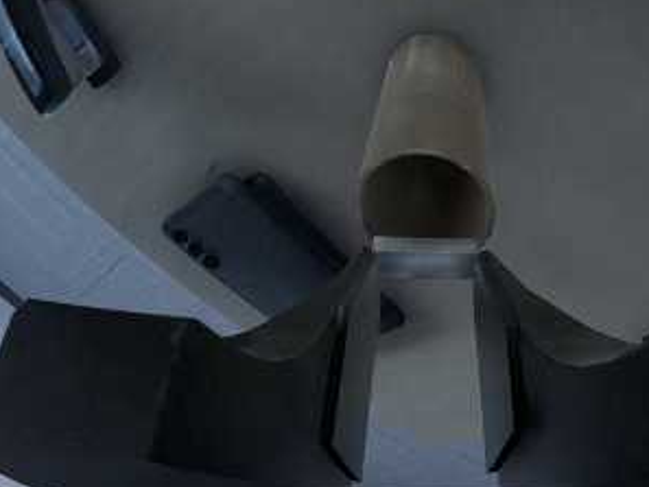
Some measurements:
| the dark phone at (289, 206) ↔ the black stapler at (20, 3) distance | 19.7 centimetres. |
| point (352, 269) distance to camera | 12.5 centimetres. |
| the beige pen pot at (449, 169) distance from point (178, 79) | 16.2 centimetres. |
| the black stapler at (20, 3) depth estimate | 20.0 centimetres. |
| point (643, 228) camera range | 26.8 centimetres. |
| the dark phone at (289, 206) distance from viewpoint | 29.9 centimetres. |
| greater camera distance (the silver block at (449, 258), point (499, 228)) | Point (499, 228). |
